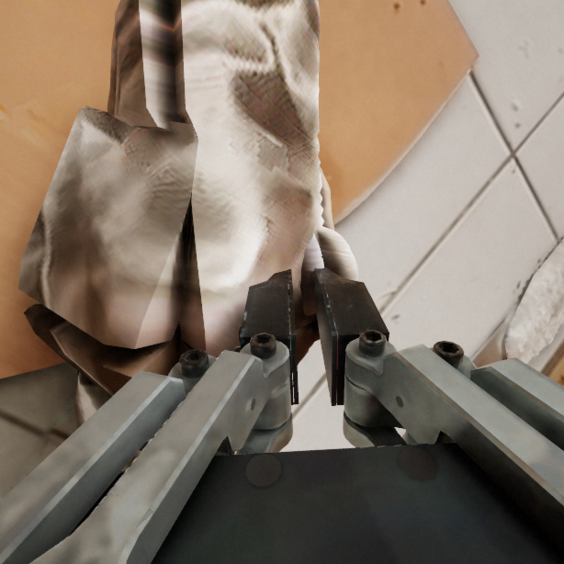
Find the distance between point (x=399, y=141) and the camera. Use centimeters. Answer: It's roughly 20 centimeters from the lens.
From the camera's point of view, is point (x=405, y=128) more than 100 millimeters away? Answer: yes
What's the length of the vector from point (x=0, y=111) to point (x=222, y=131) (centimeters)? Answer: That's roughly 10 centimeters.
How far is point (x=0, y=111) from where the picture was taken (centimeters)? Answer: It's roughly 13 centimeters from the lens.
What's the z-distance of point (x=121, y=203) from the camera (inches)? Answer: Approximately 4 inches.
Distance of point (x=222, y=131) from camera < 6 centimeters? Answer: no
